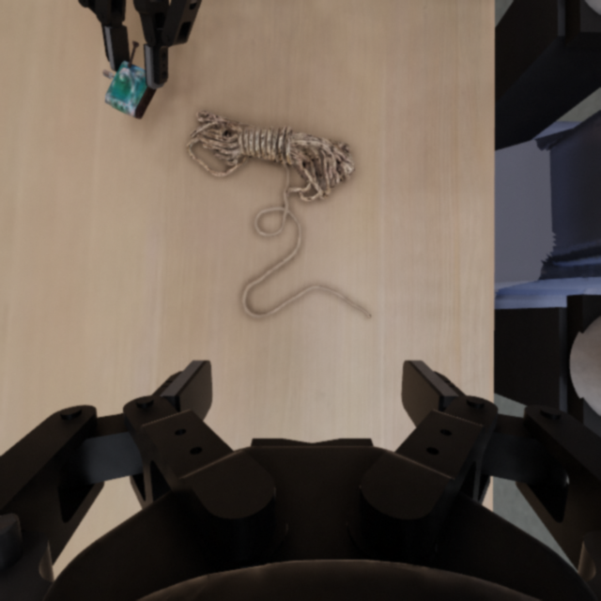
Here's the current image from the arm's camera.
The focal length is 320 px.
Is the small green toy tank at pixel [126, 99] farther from the camera than the spot at [498, 98]? (Y/N) N.
how much farther is the spot at [517, 305] compared to the spot at [139, 462]
Answer in a sentence. The additional distance from the camera to the spot at [517, 305], beyond the spot at [139, 462], is 66.7 centimetres.
For this image, is the spot at [356, 591] less than 5 centimetres away from the camera? (Y/N) Y.
Quick one: depth of the spot at [586, 456]? Answer in a sentence. The camera is separated from the spot at [586, 456] by 7.4 centimetres.
Say the depth of the spot at [285, 9]. Answer in a sentence. From where the picture was taken, the spot at [285, 9] is about 42.5 centimetres away.
How much distance separates the camera from the spot at [545, 522]? Answer in a sentence. Measured from the camera, the spot at [545, 522] is 8.3 centimetres away.
